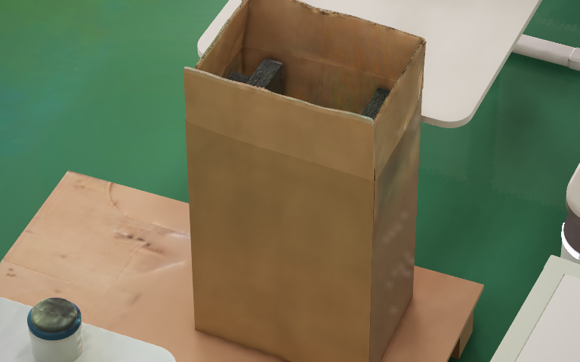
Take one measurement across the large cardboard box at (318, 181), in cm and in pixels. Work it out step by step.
Actual span ~ 46.3 cm
Edges: (188, 175), (417, 187)
Apparent span = sqrt((417 - 188)**2 + (187 - 175)**2) = 229 px
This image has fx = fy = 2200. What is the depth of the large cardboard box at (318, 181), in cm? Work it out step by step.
Depth = focal length * actual span / apparent span = 2200 * 46.3 / 229 = 444.8 cm
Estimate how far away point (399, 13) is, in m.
4.59
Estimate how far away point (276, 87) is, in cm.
438.7
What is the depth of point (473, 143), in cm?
525.2
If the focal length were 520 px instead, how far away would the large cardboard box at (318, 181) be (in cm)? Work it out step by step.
Depth = focal length * actual span / apparent span = 520 * 46.3 / 229 = 105.1 cm
